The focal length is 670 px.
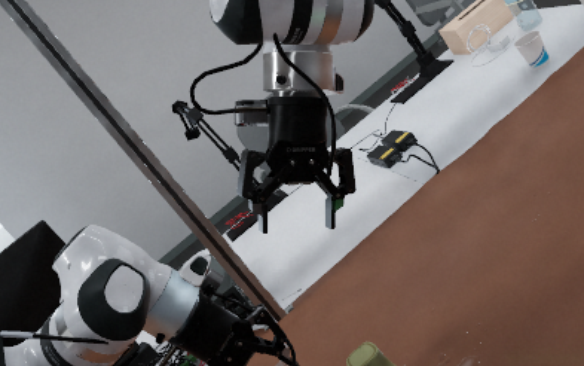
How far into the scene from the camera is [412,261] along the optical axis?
1343mm

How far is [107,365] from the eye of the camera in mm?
817

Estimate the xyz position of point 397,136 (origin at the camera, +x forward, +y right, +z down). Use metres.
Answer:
(1.866, 0.296, -0.132)

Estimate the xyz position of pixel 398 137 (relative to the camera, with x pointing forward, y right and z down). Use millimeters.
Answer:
(1849, 298, -127)

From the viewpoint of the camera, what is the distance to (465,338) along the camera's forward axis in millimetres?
1061

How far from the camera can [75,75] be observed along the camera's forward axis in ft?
4.156

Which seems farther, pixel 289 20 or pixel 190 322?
pixel 190 322

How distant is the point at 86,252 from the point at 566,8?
64.58 inches

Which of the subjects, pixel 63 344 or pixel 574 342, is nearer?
pixel 63 344

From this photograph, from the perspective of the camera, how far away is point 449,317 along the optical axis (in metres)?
1.128

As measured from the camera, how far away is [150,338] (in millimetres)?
1896

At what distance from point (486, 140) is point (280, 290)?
0.606 m

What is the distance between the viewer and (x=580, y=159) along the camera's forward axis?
4.112ft

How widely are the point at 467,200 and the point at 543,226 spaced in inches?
9.83

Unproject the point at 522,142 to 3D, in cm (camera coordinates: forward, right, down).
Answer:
(144.8, 50.3, -9.0)

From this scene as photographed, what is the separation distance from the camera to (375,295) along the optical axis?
1.329 m

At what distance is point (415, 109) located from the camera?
204.7 cm

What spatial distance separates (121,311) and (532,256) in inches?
26.92

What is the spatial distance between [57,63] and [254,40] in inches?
26.35

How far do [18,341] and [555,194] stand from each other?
1227mm

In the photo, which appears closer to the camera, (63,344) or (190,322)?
(63,344)

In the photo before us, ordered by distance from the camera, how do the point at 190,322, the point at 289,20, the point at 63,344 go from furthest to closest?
the point at 190,322 > the point at 63,344 > the point at 289,20

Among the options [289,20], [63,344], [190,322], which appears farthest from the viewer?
[190,322]
